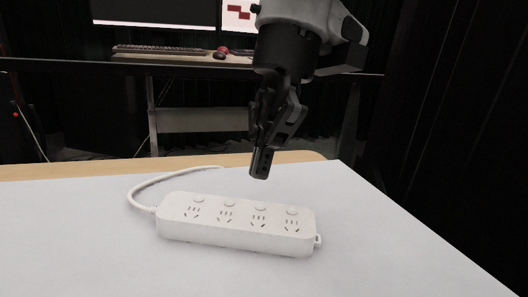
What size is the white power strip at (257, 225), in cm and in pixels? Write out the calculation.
True size ≈ 22.1 cm
Opposite edges: (150, 210), (319, 234)
Size in pixels = √((319 - 150)² + (234 - 210)²) = 171 px
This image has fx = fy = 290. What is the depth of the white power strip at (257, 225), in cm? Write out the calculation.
Depth = focal length × true size / size in pixels = 290 × 22.1 / 171 = 37.5 cm
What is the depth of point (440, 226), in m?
1.481
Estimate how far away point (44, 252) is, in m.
0.340
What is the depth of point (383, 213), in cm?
46.3
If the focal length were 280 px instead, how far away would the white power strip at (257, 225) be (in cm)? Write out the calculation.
Depth = focal length × true size / size in pixels = 280 × 22.1 / 171 = 36.2 cm
